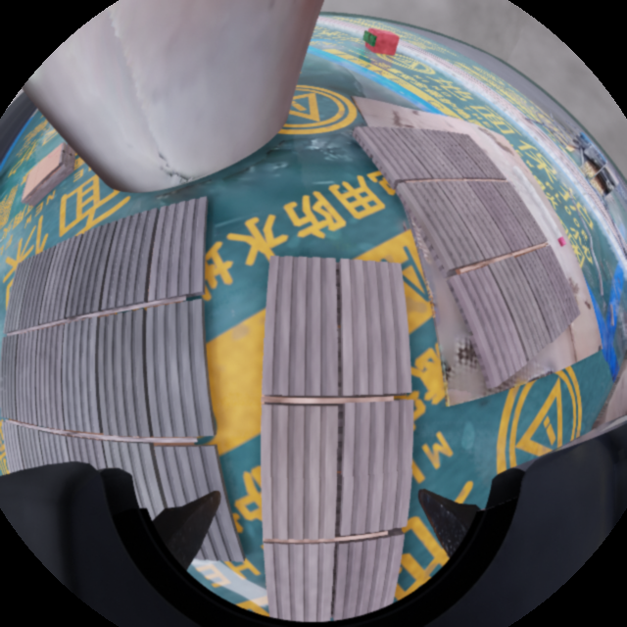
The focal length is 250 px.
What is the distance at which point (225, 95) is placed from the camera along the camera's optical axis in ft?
0.428

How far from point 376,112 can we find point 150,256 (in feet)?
1.108

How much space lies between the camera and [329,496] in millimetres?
129

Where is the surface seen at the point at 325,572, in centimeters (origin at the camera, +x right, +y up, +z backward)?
(0.8, -17.7, -10.9)

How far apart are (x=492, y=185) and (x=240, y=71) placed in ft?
0.951

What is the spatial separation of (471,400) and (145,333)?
0.254 m

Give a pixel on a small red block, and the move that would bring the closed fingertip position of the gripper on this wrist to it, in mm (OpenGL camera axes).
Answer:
[379, 45], offset (172, 802, -275)

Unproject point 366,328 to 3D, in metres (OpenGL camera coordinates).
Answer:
(0.035, -0.010, -0.164)

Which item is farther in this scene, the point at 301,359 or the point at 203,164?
the point at 203,164

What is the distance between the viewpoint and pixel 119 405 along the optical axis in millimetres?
139

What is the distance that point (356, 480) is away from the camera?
0.440 ft

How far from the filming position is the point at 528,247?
206 millimetres

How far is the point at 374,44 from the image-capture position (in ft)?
1.253

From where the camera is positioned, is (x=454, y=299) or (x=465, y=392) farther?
(x=454, y=299)

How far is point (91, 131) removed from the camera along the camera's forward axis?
103 mm

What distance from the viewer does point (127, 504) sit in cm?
0.9

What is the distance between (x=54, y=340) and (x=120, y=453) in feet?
0.407

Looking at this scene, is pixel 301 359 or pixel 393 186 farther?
pixel 393 186
